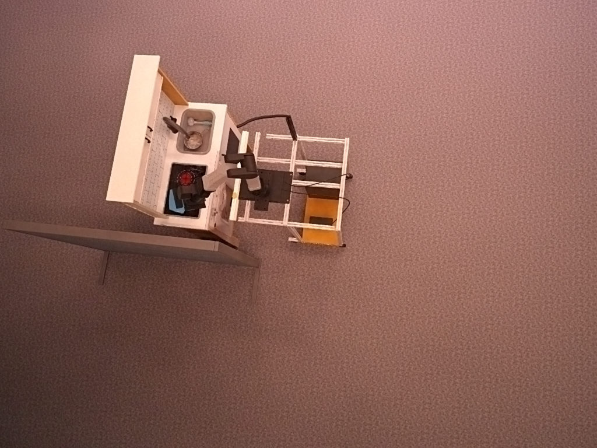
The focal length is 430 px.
| line length the point at (x=71, y=375) to the silver metal pot near (x=190, y=144) (m) | 1.68 |
| line length the point at (x=375, y=182) to the point at (x=367, y=376) (m) | 1.17 |
| line length the point at (x=62, y=303) to the point at (x=76, y=278) (m) | 0.18 |
| line length the point at (x=358, y=311) to the point at (x=421, y=411) (m) | 0.65 |
| the silver metal pot near (x=190, y=144) depth from viewpoint (m) | 2.27 |
